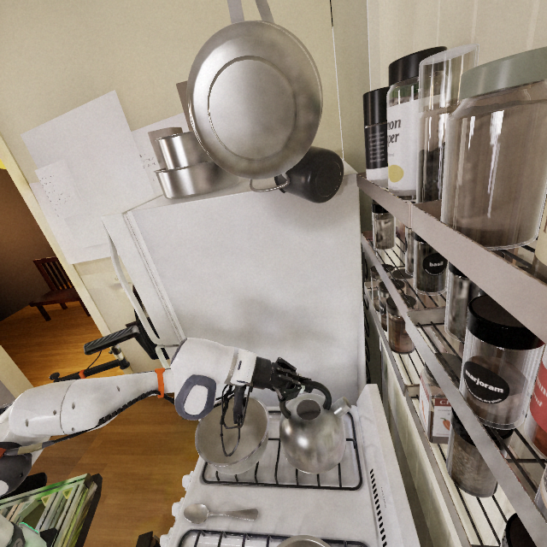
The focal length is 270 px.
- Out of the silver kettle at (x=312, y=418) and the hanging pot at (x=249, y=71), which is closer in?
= hanging pot
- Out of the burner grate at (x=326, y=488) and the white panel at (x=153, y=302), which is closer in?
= burner grate
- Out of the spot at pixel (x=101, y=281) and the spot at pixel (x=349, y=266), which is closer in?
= spot at pixel (x=349, y=266)
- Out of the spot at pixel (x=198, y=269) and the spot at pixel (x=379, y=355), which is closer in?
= spot at pixel (x=198, y=269)
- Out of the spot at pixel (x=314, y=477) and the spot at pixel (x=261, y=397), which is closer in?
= spot at pixel (x=314, y=477)
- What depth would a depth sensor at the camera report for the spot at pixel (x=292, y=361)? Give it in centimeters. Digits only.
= 97
